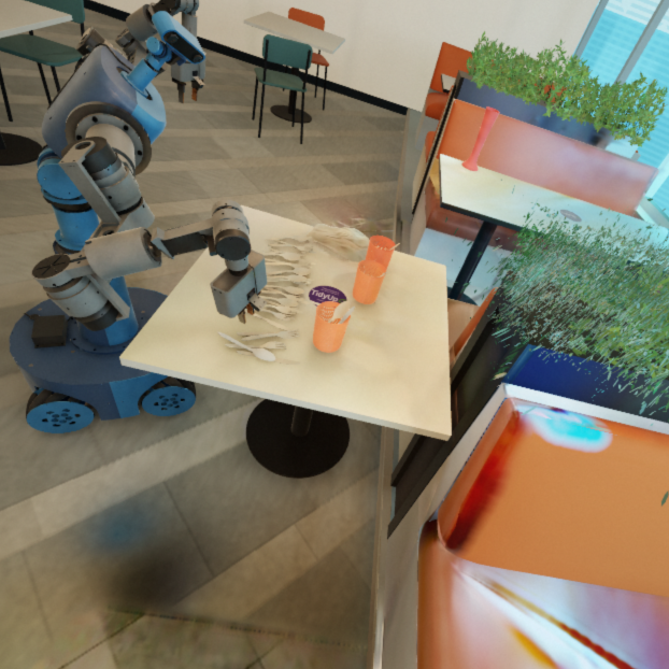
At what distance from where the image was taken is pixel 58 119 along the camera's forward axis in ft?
3.54

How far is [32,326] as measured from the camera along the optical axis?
63.53 inches

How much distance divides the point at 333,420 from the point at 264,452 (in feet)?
1.10

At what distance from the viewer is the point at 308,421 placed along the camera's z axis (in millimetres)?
1671

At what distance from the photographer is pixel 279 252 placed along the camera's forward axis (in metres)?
1.38

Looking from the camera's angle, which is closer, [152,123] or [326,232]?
[152,123]

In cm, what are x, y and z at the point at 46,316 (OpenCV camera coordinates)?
(-101.5, -5.8, 160.4)

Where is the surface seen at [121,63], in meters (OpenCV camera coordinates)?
(-0.538, -0.690, 1.159)

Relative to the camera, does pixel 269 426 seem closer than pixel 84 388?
No

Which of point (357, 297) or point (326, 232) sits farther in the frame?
point (326, 232)

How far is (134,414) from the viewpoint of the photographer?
5.411 ft

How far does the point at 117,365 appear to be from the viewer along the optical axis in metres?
1.55

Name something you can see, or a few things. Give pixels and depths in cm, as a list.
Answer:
- orange mesh cup (327,342): 107.2 cm

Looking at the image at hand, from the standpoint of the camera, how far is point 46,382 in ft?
4.82

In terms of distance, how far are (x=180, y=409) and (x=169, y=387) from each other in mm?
148

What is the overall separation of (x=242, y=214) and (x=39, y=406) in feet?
3.83

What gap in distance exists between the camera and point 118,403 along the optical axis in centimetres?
157.9

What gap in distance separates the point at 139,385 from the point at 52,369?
25.9cm
